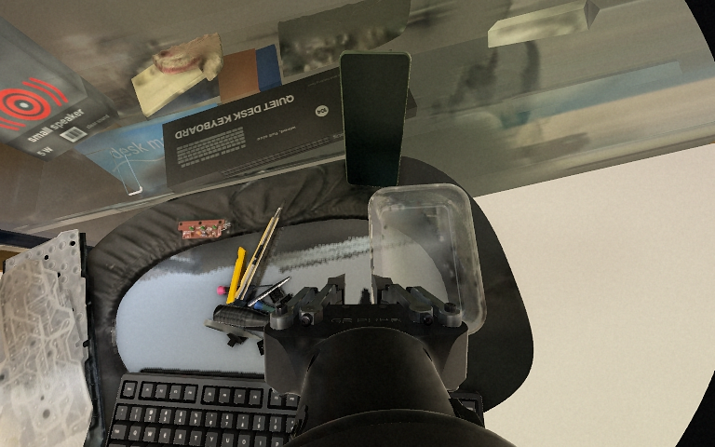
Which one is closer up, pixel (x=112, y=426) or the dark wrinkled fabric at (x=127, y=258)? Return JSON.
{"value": "pixel (x=112, y=426)"}

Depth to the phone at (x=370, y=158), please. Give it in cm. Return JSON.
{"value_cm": 33.5}

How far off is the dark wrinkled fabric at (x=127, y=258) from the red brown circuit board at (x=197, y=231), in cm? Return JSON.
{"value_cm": 11.2}

